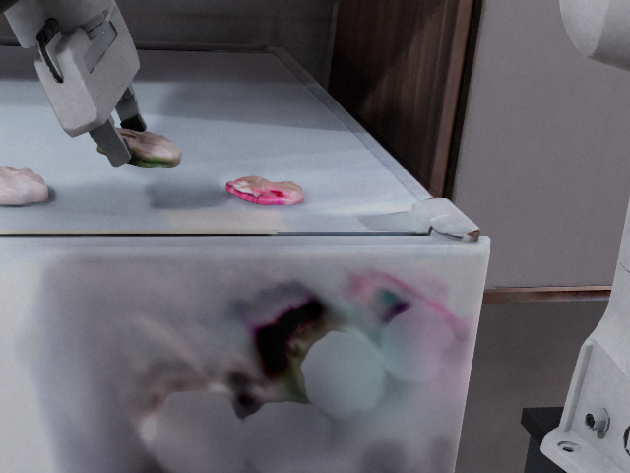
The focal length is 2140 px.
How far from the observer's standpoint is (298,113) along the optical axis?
7.292 ft

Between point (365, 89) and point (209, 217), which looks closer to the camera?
point (209, 217)

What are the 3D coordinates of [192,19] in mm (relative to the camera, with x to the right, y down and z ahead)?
(-139, -246, 2428)

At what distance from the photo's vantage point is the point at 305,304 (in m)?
1.859

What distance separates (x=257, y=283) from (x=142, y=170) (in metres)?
0.221

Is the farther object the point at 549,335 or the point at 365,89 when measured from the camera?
the point at 549,335

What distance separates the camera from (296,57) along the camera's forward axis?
2490 mm

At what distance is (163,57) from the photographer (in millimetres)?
2354

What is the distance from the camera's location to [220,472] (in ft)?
6.214

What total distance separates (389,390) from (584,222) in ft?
1.514

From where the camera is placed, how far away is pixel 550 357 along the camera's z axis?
277.5 centimetres

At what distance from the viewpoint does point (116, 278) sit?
70.49 inches

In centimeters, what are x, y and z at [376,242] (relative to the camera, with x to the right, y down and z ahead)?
(5.4, 0.6, 187.6)

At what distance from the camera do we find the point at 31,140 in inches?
80.28

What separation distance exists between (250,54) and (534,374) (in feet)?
2.102

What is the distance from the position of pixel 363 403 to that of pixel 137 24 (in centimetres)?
67.1

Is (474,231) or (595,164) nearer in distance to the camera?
(474,231)

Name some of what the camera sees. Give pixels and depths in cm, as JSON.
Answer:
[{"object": "white hinge cover", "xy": [450, 218], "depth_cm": 193.7}]
